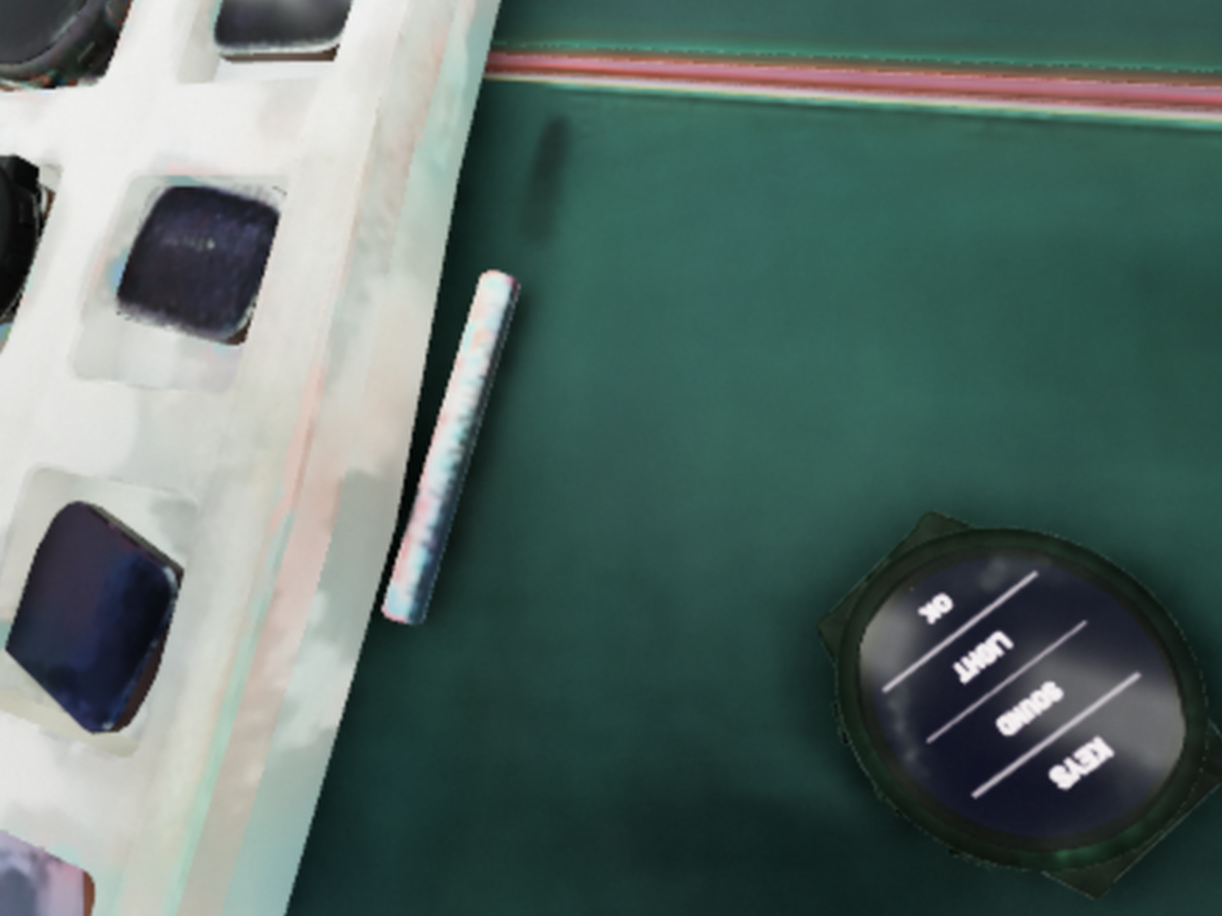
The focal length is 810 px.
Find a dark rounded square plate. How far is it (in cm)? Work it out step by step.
Position in the image: (115, 630)
Edges: (64, 710), (126, 523)
Apparent size = sqrt((126 - 64)^2 + (710 - 523)^2) = 197 px
Physical size ≈ 4.1 cm
Distance = focal length * physical size / apparent size = 810 * 4.1 / 197 = 16.9 cm
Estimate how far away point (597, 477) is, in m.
0.18
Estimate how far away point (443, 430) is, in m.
0.19
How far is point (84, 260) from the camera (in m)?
0.20
